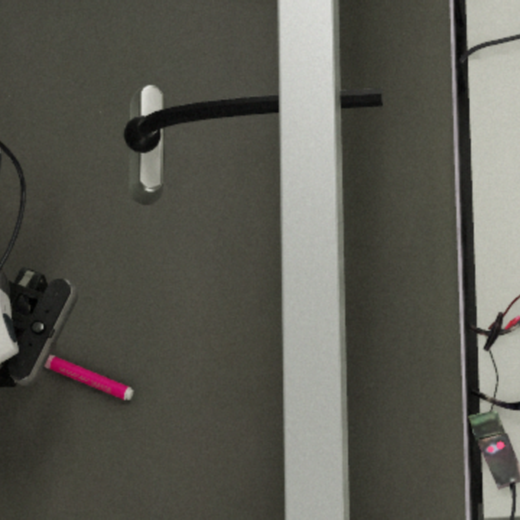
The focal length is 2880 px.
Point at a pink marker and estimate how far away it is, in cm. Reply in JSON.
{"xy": [57, 366], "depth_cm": 319.4}
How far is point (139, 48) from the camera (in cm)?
330.9
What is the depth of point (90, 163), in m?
3.27
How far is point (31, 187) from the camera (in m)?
3.27
